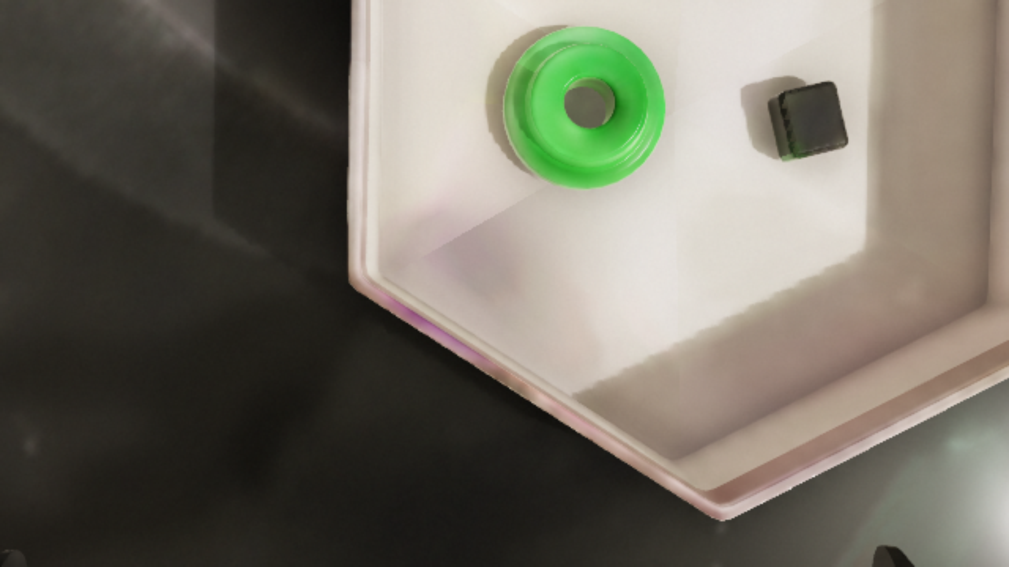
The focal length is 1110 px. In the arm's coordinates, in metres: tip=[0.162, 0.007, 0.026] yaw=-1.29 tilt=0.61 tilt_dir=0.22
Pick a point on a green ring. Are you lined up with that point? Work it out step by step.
Green ring: pixel (535, 103)
Going straight down, the gripper lands at: (453, 392)
Gap right in the picture ≈ 0.017 m
Gap up in the picture ≈ 0.059 m
Picture right, in the arm's axes = (cos(yaw), sin(yaw)) = (cos(-1.29), sin(-1.29)) = (0.277, -0.961)
Picture up, in the arm's axes = (-sin(yaw), cos(yaw)) = (0.961, 0.277)
Move = gap right × picture right + gap up × picture up = 0.017 × (0.277, -0.961) + 0.059 × (0.961, 0.277) = (0.061, 0.000) m
New position = tip + move = (0.162, 0.007) + (0.061, 0.000) = (0.223, 0.007) m
Distance to move = √(0.061² + 0.000²) = 0.061 m
Lined up (within 0.02 m)? 0.061 ≥ 0.02, so no
